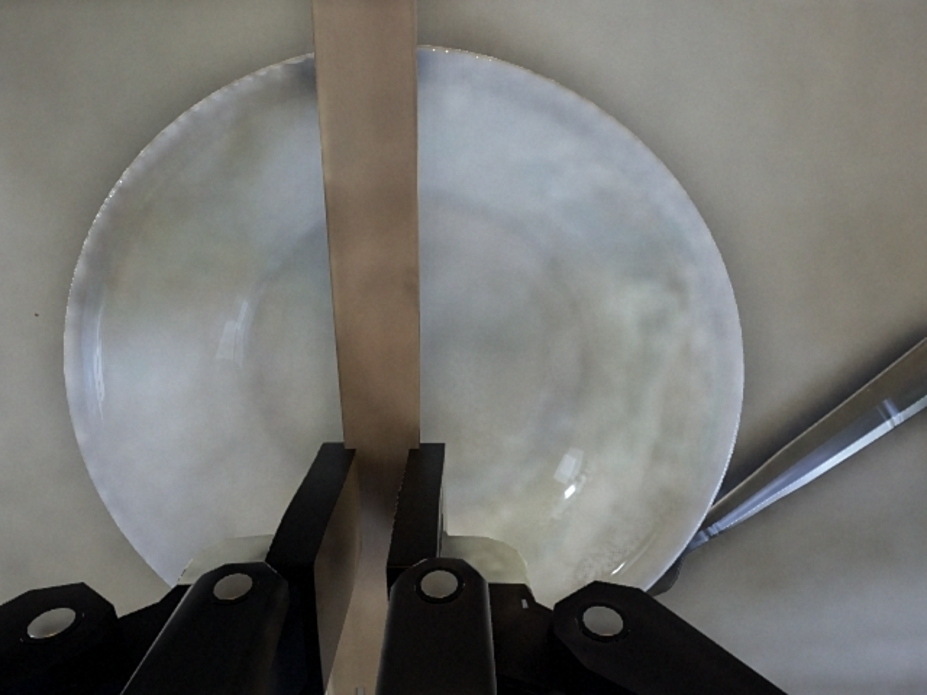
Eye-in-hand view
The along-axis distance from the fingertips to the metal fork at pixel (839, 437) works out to 3.4 cm.
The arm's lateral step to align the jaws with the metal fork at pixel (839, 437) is 10.8 cm right.
